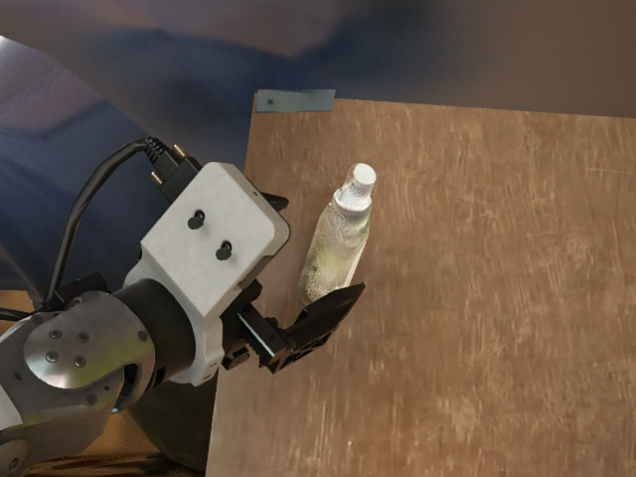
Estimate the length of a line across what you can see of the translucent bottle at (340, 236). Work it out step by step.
True span ≈ 2.8 cm
Endpoints: (316, 228), (364, 244)
Span in the image = √((364 − 316)² + (244 − 228)²) = 51 px
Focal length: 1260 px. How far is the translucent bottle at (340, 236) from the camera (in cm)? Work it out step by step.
Depth = focal length × true span ÷ span in the image = 1260 × 2.8 ÷ 51 = 69.2 cm
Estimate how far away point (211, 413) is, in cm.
118.7
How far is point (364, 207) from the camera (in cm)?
65.2
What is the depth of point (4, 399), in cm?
52.4
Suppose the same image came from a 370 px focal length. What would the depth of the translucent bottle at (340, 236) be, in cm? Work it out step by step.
Depth = focal length × true span ÷ span in the image = 370 × 2.8 ÷ 51 = 20.3 cm
